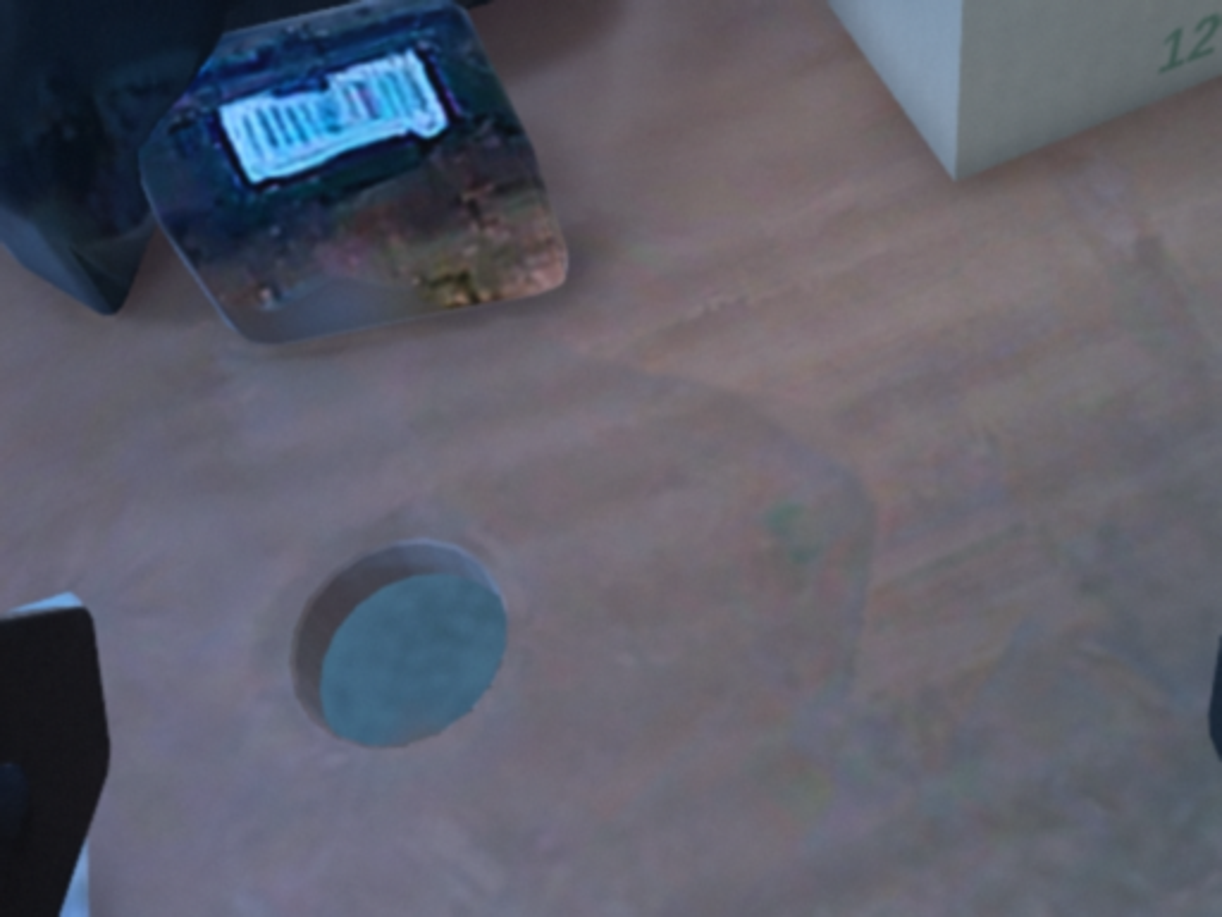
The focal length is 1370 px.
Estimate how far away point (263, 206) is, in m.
0.306
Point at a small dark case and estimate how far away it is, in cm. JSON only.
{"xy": [366, 173], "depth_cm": 30.5}
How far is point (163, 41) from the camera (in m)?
0.328
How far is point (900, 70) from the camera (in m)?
0.342
